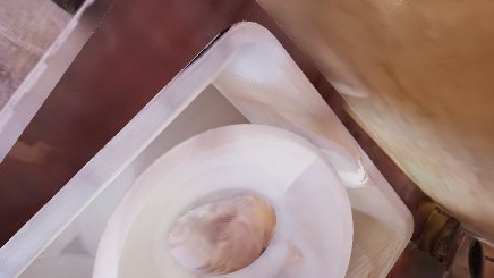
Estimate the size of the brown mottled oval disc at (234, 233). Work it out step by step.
True size ≈ 17.6 cm
Opposite edges: (171, 249), (276, 223)
Size in the image = √((276 − 171)² + (249 − 223)²) = 108 px
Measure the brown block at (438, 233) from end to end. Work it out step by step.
True size ≈ 14.8 cm
Opposite edges: (430, 254), (447, 214)
Size in the image = √((447 − 430)² + (254 − 214)²) = 43 px
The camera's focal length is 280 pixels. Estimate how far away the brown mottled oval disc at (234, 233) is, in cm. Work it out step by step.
Distance = focal length × true size ÷ size in the image = 280 × 17.6 ÷ 108 = 45.6 cm
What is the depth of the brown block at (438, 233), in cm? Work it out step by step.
Distance = focal length × true size ÷ size in the image = 280 × 14.8 ÷ 43 = 96.4 cm
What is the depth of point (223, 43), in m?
0.27
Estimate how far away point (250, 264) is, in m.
0.50
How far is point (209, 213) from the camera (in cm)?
43.3
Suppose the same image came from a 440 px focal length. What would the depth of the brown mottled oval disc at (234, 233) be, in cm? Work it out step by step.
Distance = focal length × true size ÷ size in the image = 440 × 17.6 ÷ 108 = 71.7 cm
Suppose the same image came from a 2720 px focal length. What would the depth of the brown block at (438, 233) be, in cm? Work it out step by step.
Distance = focal length × true size ÷ size in the image = 2720 × 14.8 ÷ 43 = 936.2 cm
